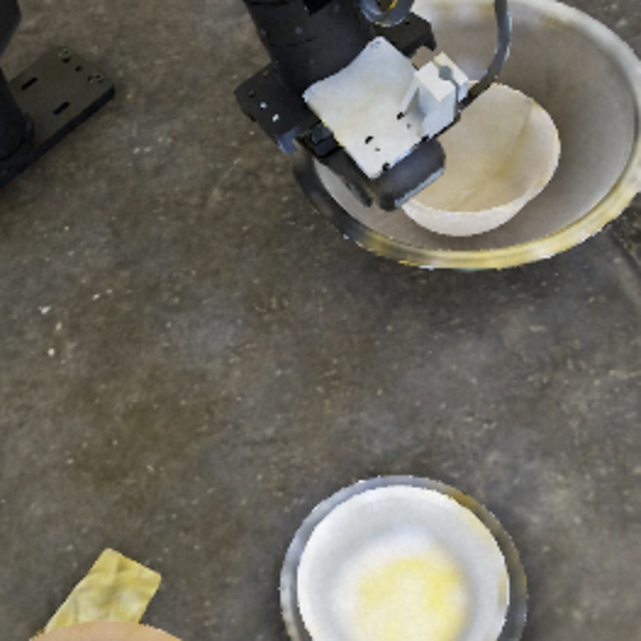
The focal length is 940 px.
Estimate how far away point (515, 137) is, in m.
0.629
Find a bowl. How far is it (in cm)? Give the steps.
Position in the image: (420, 600)
Endpoints: (297, 589), (508, 589)
Size in pixels = 508 - 297 = 211 px
Actual size ≈ 10.9 cm
Depth = focal length * actual size / size in pixels = 940 * 10.9 / 211 = 48.6 cm
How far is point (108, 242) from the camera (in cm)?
66.3
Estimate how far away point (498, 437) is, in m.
0.565
